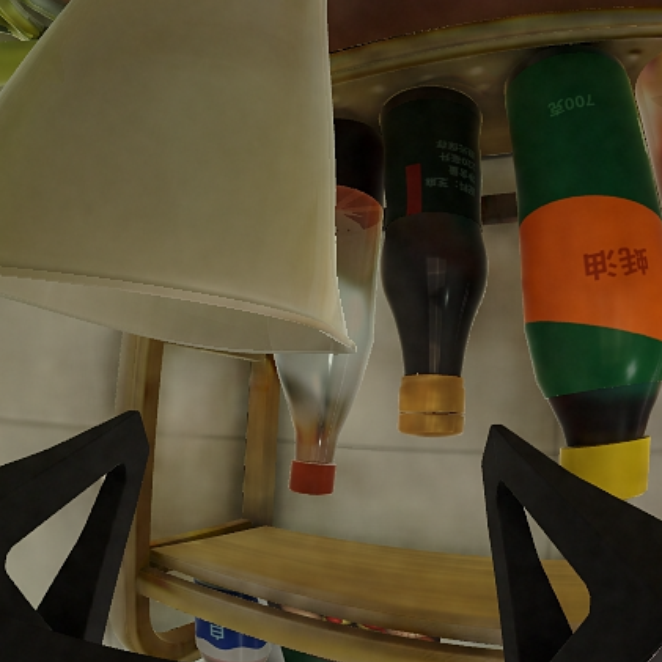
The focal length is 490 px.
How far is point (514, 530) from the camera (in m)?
0.10
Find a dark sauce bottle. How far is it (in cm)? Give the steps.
Pixel: (434, 123)
Opposite edges: (380, 261), (487, 260)
Apparent span = √((487 − 380)² + (261 − 260)²) = 107 px
Physical span ≈ 5.8 cm
Depth = focal length × physical span ÷ apparent span = 490 × 5.8 ÷ 107 = 26.6 cm
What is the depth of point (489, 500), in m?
0.11
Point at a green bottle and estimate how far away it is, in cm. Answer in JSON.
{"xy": [596, 249], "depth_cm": 19.3}
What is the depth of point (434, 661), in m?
0.16
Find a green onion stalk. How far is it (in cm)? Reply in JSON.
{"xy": [43, 2], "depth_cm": 17.2}
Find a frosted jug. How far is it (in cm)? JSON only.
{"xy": [180, 206], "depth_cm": 10.3}
